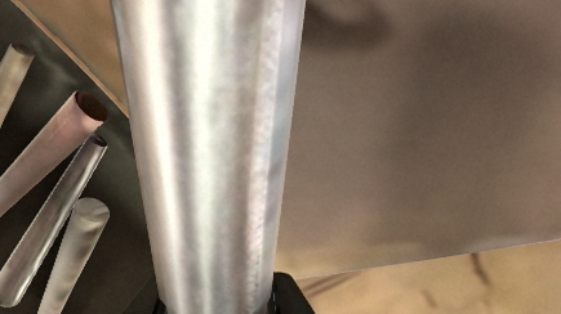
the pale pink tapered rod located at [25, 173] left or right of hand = Left
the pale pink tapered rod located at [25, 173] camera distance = 31.5 cm
